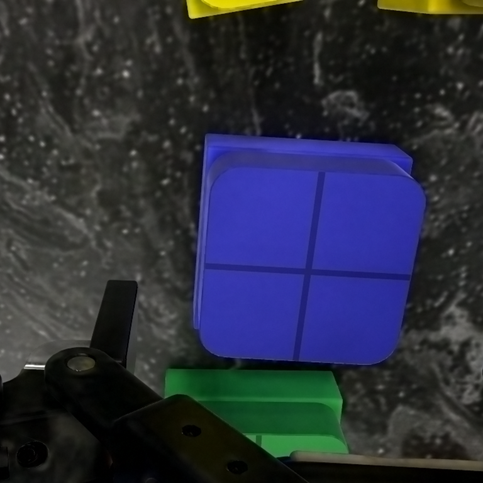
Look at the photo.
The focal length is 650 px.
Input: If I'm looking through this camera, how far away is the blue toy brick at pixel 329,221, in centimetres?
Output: 18.4 centimetres
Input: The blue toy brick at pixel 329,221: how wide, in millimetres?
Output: 63 millimetres
